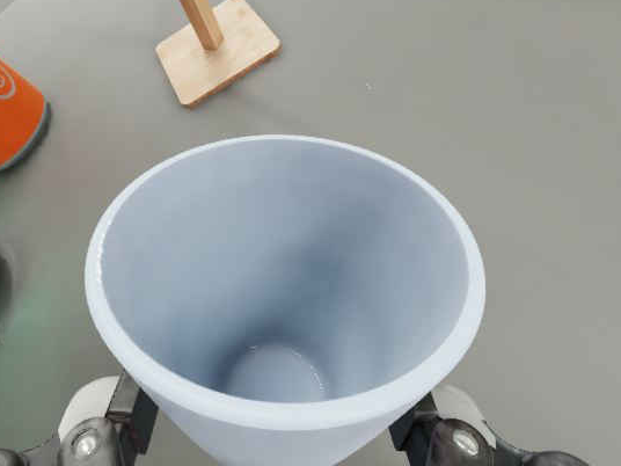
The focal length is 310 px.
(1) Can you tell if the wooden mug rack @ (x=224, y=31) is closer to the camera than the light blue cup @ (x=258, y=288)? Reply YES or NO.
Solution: NO
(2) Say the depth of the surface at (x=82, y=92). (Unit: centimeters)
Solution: 46.3 cm from the camera.
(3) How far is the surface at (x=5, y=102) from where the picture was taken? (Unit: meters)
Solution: Approximately 0.380 m.
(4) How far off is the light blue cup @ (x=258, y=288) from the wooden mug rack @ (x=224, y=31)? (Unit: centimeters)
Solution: Somewhere around 45.4 cm.
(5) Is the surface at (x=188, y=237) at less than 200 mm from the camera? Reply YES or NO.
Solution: YES
